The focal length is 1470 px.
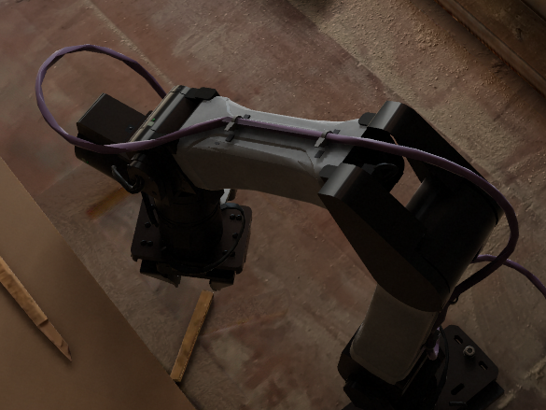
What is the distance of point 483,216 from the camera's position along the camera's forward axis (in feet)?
3.453

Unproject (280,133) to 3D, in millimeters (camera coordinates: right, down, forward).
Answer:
(6, -53, 1085)

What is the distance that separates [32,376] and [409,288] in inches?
13.76

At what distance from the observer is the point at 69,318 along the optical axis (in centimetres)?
124.2

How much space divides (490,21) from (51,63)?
0.561 meters

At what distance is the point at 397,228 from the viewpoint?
1.018 meters

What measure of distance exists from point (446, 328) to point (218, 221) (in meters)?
0.271

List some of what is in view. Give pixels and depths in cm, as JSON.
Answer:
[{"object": "short wooden stick", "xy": [206, 295], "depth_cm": 148.1}]

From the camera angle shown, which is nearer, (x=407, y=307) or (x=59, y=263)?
(x=407, y=307)

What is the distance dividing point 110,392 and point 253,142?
256 mm

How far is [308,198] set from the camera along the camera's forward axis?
3.568 ft

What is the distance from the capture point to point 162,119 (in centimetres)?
118.1

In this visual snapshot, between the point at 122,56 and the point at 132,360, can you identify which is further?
the point at 122,56

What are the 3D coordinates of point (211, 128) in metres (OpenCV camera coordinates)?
(-0.047, -0.059, 1.134)

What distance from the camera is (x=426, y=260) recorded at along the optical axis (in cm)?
102.8

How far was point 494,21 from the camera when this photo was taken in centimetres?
160.1

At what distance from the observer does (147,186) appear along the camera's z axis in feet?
3.909

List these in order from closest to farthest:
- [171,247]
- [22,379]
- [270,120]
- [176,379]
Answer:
[270,120]
[22,379]
[171,247]
[176,379]
